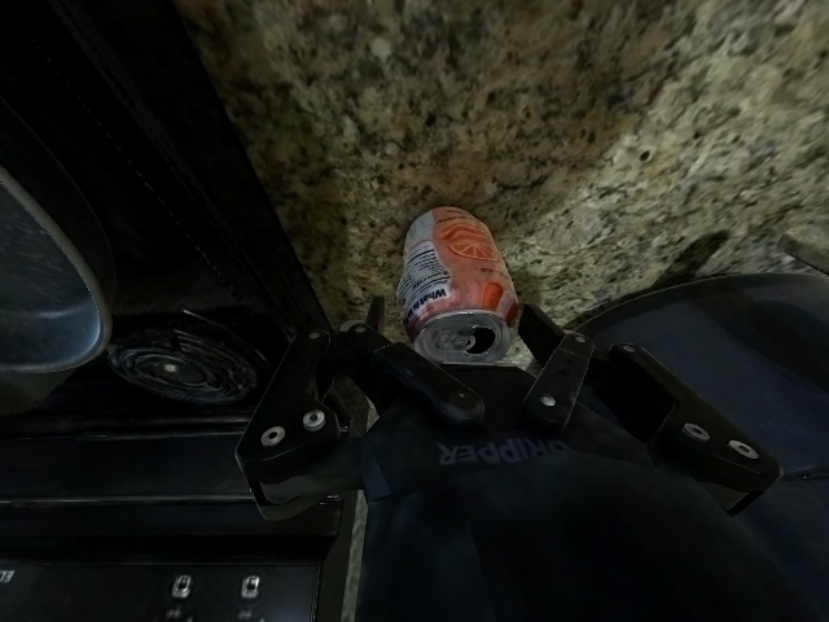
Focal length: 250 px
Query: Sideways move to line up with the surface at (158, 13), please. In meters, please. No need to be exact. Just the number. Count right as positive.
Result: -0.15
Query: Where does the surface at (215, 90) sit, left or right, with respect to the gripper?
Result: left
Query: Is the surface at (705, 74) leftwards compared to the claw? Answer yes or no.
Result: no
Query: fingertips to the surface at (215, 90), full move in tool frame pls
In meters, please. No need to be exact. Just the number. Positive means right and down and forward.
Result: (-0.15, -0.12, 0.05)
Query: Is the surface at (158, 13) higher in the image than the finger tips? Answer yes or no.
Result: yes
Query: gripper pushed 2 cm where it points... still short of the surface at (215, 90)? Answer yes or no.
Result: yes
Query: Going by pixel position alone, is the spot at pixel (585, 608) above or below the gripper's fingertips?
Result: below
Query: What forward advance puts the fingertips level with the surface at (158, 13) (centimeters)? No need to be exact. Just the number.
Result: 3
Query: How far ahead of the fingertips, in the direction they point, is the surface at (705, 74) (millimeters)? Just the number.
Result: 43
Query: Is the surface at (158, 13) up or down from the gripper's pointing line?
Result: up
